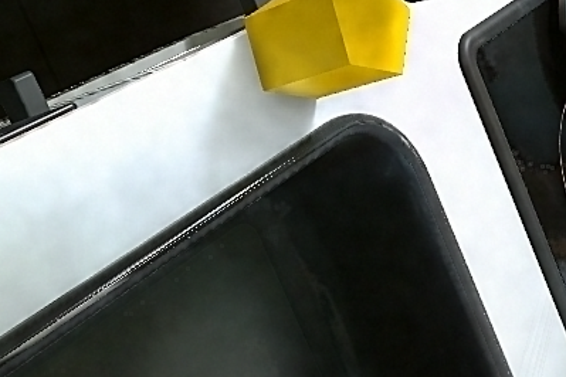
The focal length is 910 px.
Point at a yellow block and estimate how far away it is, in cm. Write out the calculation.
Pixel: (358, 30)
Opposite edges: (252, 53), (409, 8)
Apparent span = sqrt((409 - 252)**2 + (53 - 8)**2) = 163 px
True span ~ 5.5 cm
Distance from the camera = focal length * true span / apparent span = 910 * 5.5 / 163 = 30.7 cm
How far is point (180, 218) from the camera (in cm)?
26.5
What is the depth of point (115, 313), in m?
0.311
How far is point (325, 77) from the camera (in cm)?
29.1
